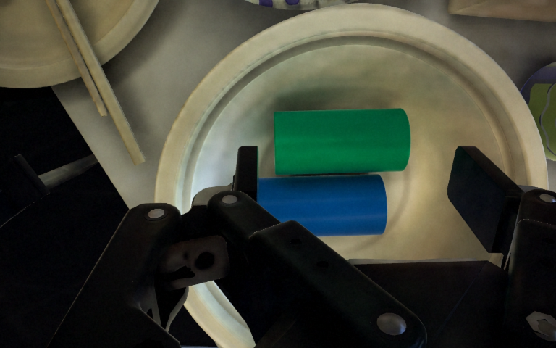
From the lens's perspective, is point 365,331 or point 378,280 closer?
point 365,331

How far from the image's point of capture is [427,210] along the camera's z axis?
223 mm

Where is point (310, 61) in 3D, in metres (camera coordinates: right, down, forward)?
(0.013, -0.046, 0.179)

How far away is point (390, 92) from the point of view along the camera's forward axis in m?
0.206

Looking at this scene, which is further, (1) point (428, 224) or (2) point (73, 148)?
(2) point (73, 148)

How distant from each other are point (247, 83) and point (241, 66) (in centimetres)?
1.1

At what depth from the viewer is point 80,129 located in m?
0.221

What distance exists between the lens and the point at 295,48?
164 mm

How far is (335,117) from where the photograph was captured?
7.56 inches

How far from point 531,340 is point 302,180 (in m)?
0.137

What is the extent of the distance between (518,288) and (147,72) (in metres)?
0.187

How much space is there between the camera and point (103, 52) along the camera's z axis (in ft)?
0.647

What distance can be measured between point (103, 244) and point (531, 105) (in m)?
0.997

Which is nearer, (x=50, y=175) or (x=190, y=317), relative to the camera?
(x=50, y=175)

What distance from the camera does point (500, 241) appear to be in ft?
0.430

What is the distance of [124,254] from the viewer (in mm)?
95

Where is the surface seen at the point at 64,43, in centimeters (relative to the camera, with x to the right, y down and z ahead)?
(-10.0, -6.1, 20.4)
